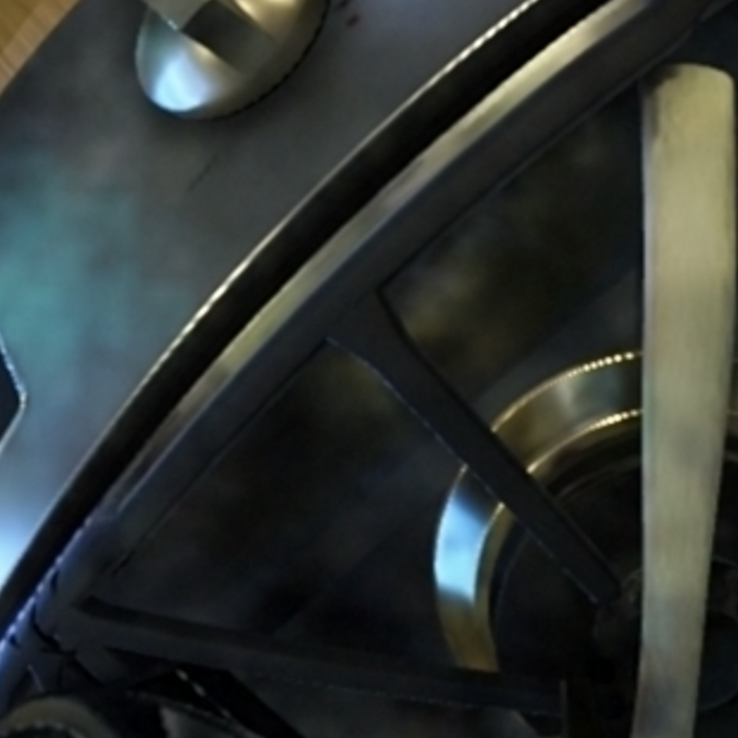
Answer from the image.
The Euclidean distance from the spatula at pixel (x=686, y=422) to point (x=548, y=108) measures 7 cm.
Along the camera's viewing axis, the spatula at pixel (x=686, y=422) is 13 cm out.
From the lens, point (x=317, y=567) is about 24 cm away.
